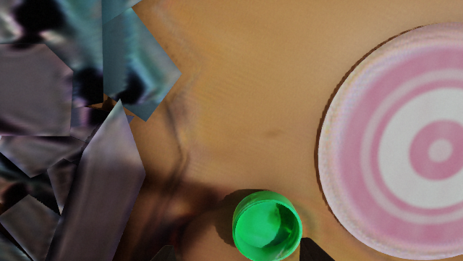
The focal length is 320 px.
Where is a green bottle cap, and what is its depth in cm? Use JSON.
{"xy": [270, 239], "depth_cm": 14.7}
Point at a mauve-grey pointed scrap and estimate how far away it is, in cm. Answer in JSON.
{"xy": [100, 177], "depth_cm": 13.1}
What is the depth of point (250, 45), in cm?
13.0
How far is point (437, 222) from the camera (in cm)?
14.6
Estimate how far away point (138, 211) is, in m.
0.14
